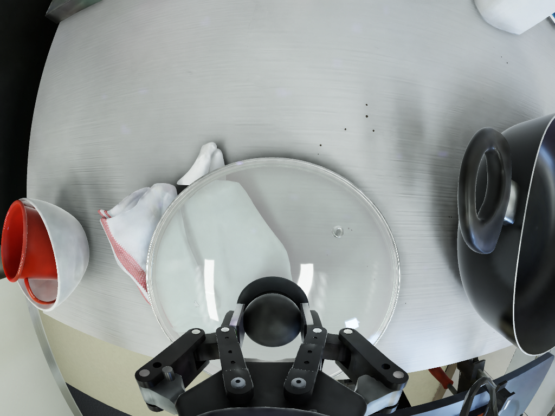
Input: Out of the surface at (360, 368) and the surface at (51, 89), which one is the farther away?
Output: The surface at (51, 89)
Input: What's the distance from my viewpoint to the surface at (234, 16)? Roughly is fine.
Output: 22 cm
Input: What's the range from the camera to the surface at (435, 23)? Roughly is fine.
Output: 20 cm
Input: Calculate the distance from the surface at (360, 368) to the surface at (349, 177). Roughly is fine.
Output: 16 cm
Input: Judging from the image, how far is the surface at (234, 16) from the surface at (336, 397)? Roughly is fine.
Output: 33 cm
Input: camera to the surface at (349, 177) distance pls
Roughly is fine.
Output: 22 cm
